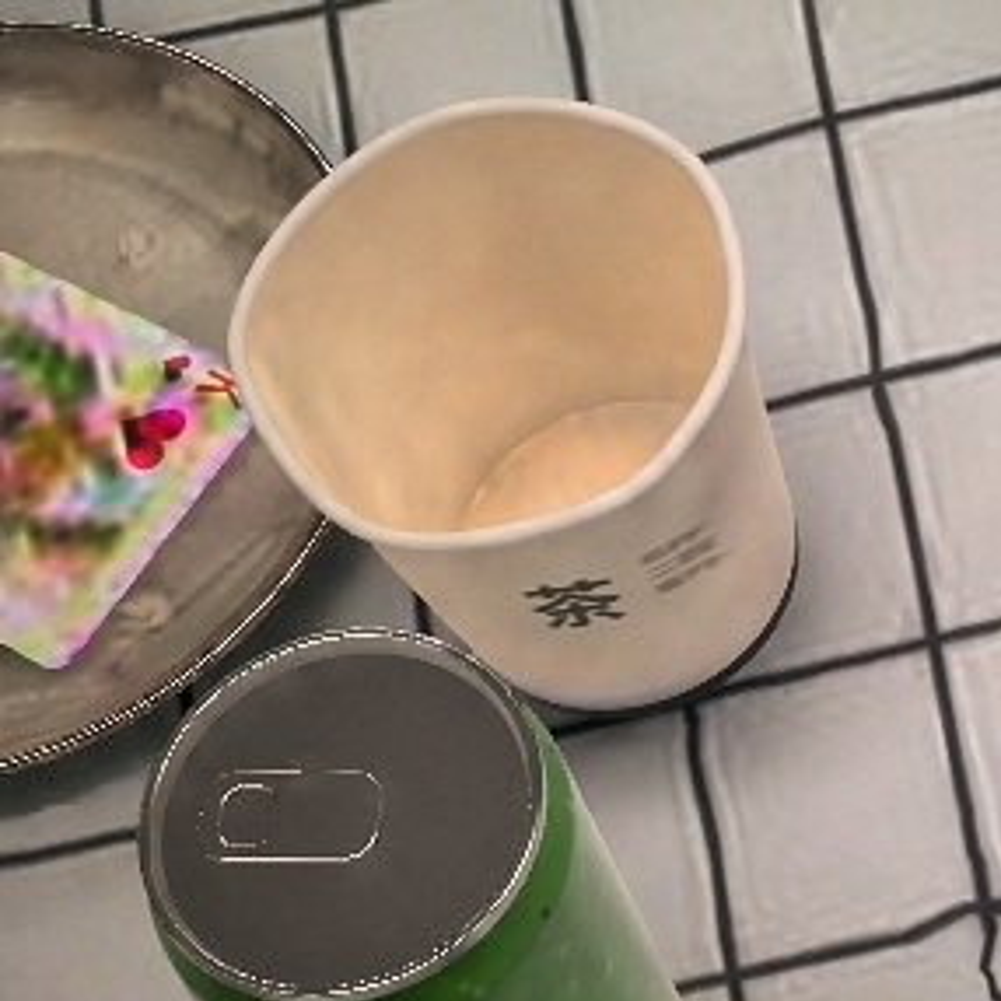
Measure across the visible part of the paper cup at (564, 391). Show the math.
True span ≈ 6.8 cm
Edges: (392, 565), (734, 222)
Apparent span = √((734 − 392)² + (565 − 222)²) = 484 px
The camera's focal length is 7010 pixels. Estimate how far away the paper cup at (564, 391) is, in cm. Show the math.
Depth = focal length × true span / apparent span = 7010 × 6.8 / 484 = 98.5 cm
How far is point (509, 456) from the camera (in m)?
1.069
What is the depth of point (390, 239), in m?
1.020
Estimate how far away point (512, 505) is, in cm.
106.3
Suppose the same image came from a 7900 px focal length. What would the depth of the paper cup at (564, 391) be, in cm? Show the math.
Depth = focal length × true span / apparent span = 7900 × 6.8 / 484 = 111.0 cm
